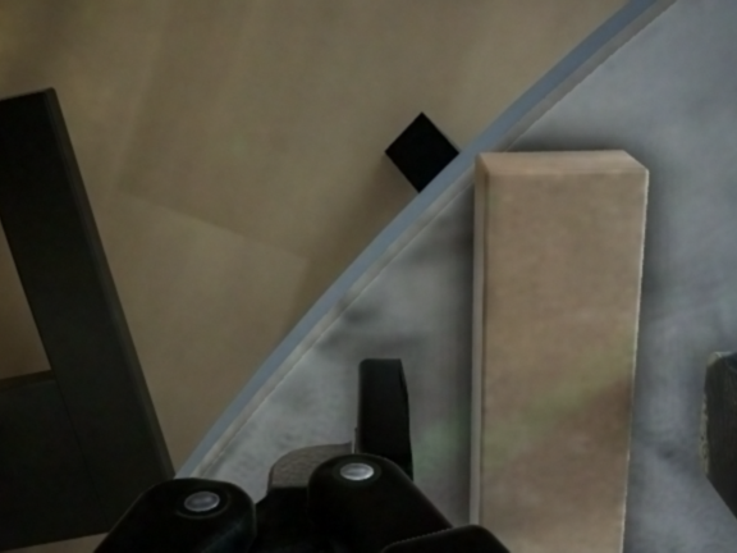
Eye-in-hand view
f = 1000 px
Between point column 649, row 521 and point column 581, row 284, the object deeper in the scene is point column 649, row 521.
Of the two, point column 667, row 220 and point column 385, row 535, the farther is point column 667, row 220.
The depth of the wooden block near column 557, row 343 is 16.0 cm.
